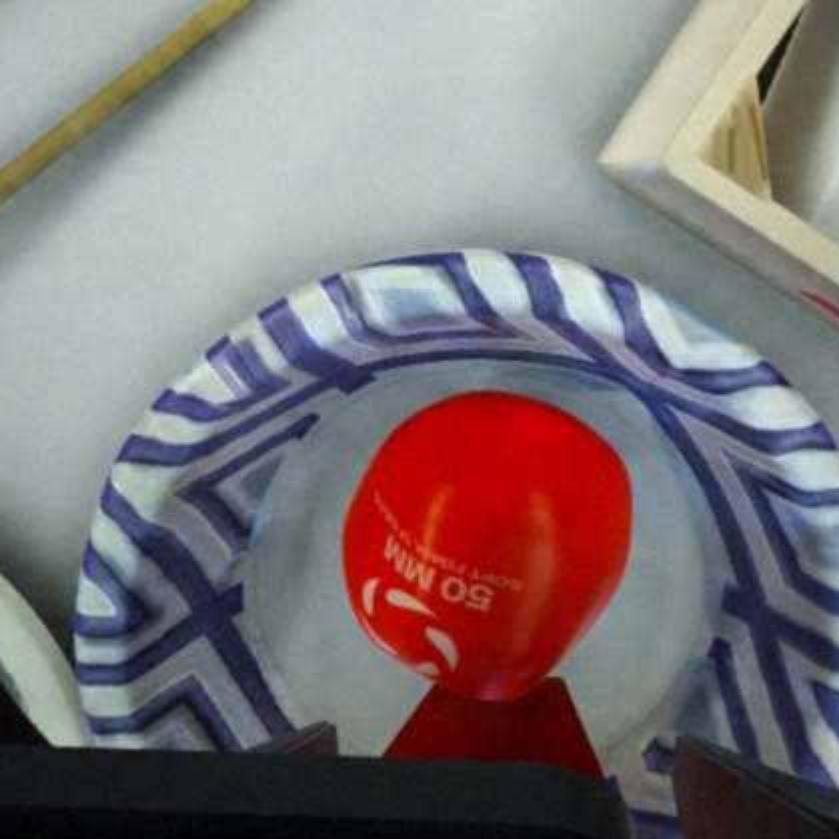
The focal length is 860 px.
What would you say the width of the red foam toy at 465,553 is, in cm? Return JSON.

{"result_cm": 5.1}

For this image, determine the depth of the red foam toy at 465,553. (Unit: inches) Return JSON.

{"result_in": 5.7}

